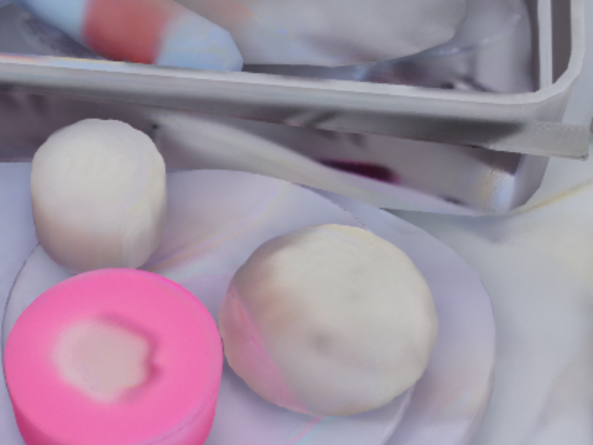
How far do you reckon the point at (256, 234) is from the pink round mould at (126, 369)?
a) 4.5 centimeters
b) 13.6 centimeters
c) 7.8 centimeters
c)
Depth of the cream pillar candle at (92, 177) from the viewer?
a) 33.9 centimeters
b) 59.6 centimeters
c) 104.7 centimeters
c)
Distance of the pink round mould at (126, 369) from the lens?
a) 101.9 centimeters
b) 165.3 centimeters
a)
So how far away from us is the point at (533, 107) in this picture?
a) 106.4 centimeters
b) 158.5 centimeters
a)
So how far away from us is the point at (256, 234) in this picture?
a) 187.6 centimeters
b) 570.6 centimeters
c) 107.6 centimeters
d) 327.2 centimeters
c)
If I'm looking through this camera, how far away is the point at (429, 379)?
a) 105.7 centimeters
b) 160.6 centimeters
a)
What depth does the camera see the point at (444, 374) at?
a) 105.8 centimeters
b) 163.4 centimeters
a)
